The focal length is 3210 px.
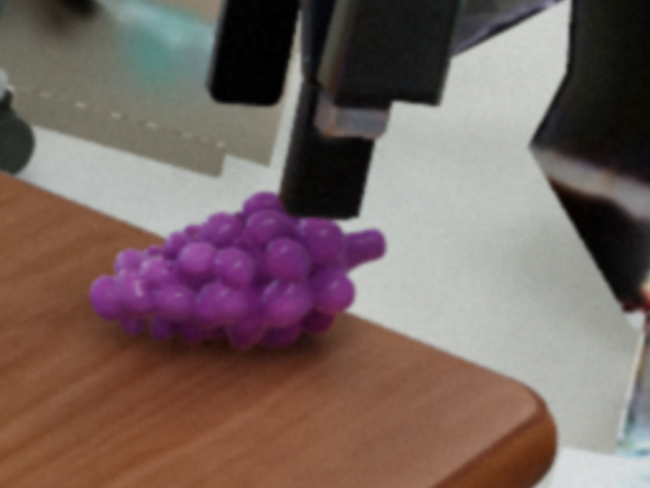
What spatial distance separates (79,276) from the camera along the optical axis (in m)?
0.928

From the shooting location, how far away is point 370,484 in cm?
84.3

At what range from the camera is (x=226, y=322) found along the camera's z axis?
2.954 feet

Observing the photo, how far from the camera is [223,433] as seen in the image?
0.854 metres

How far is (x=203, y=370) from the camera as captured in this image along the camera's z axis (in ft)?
2.909

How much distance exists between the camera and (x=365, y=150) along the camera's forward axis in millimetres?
848

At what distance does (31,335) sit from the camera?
88.7 cm

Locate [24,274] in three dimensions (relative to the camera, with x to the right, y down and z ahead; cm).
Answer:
(-8.7, 0.9, 92.3)

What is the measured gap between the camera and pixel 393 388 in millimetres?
899

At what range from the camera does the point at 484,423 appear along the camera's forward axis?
88.9cm
